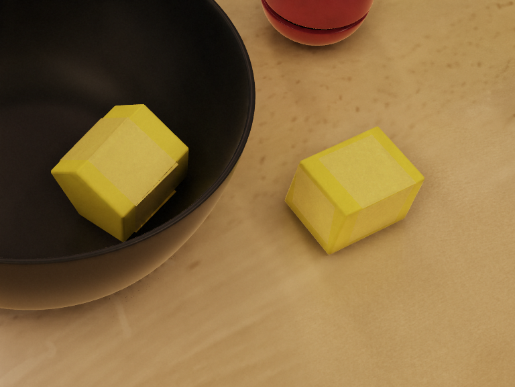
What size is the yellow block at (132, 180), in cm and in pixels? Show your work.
True size ≈ 4.2 cm
Edges: (85, 133), (160, 207)
Apparent size = √((160 − 85)² + (207 − 133)²) = 105 px
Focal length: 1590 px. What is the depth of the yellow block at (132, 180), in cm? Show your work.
Depth = focal length × true size / apparent size = 1590 × 4.2 / 105 = 63.6 cm
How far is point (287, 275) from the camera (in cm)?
63.9
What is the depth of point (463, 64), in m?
0.721
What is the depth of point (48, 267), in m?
0.554
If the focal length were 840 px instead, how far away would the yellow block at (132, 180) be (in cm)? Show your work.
Depth = focal length × true size / apparent size = 840 × 4.2 / 105 = 33.6 cm
